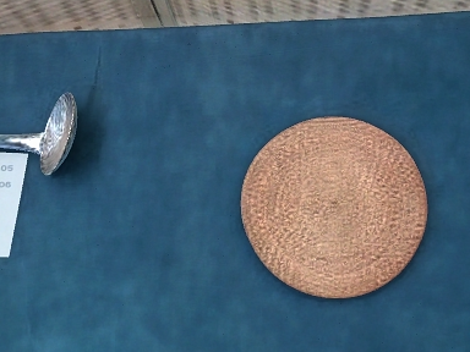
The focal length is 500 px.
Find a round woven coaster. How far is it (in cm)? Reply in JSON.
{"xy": [360, 208], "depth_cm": 41.9}
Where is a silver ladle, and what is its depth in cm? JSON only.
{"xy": [50, 148], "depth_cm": 44.7}
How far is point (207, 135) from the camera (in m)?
0.451
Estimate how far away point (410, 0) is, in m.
0.585
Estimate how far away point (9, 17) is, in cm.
72.4
